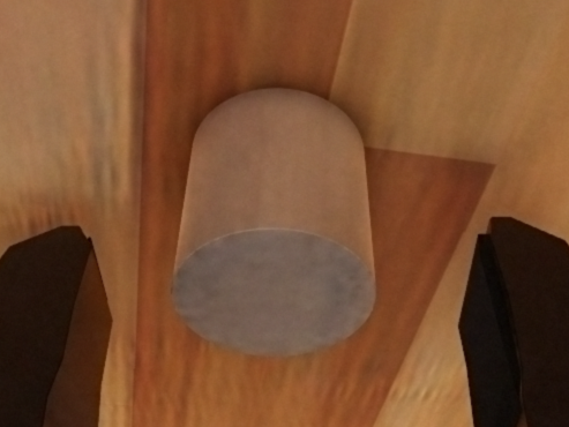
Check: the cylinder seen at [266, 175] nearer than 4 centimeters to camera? no
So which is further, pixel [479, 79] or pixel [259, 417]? pixel [259, 417]
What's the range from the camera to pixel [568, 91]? 11.9 centimeters
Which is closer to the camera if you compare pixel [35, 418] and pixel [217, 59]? pixel [35, 418]
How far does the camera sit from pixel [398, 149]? 12.8 centimeters
